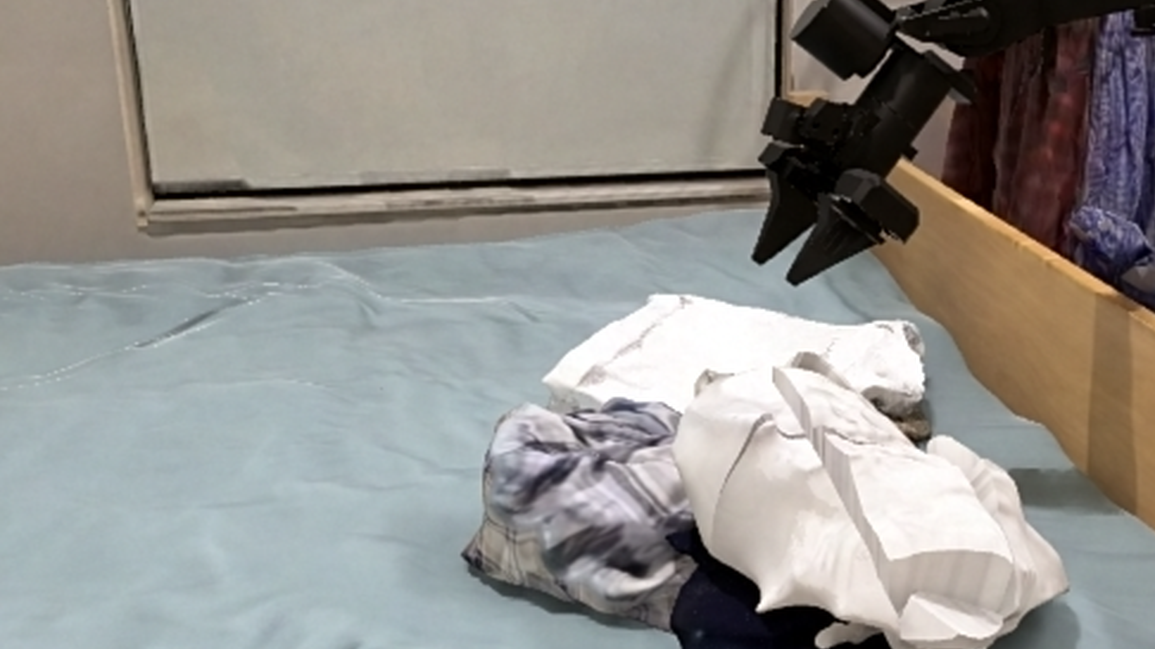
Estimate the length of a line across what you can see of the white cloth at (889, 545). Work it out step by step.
Actual span ≈ 26.4 cm
Opposite edges: (682, 418), (1016, 624)
Apparent span = √((1016 − 682)² + (624 − 418)²) = 392 px
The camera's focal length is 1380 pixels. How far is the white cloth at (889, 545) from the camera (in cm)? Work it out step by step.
Depth = focal length × actual span ÷ apparent span = 1380 × 26.4 ÷ 392 = 92.9 cm
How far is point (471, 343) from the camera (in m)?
1.702
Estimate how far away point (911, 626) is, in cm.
85.4
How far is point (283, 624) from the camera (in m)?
1.038
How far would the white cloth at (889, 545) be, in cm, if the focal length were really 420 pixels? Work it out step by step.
Depth = focal length × actual span ÷ apparent span = 420 × 26.4 ÷ 392 = 28.3 cm
